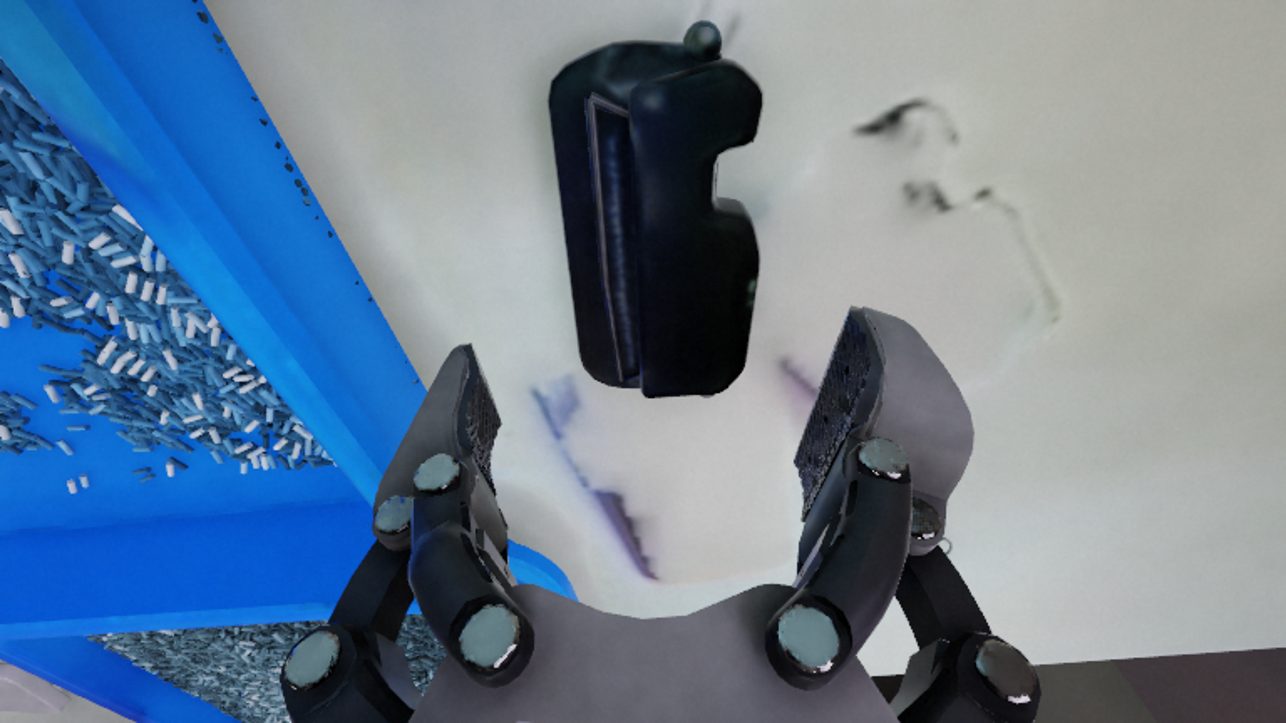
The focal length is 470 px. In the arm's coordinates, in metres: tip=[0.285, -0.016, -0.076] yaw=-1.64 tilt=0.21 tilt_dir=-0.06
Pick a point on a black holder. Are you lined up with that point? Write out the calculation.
Black holder: at (633, 245)
Where the gripper would land: (653, 305)
Gap right in the picture ≈ -0.006 m
Gap up in the picture ≈ 0.018 m
Picture right, in the arm's axes = (cos(yaw), sin(yaw)) = (cos(-1.64), sin(-1.64)) = (-0.069, -0.998)
Picture up, in the arm's axes = (-sin(yaw), cos(yaw)) = (0.998, -0.069)
Move = gap right × picture right + gap up × picture up = -0.006 × (-0.069, -0.998) + 0.018 × (0.998, -0.069) = (0.018, 0.005) m
Goal = tip + move = (0.285, -0.016) + (0.018, 0.005) = (0.303, -0.011) m
Distance to move = √(0.018² + 0.005²) = 0.019 m
Lined up (within 0.02 m)? 0.019 < 0.02, so yes
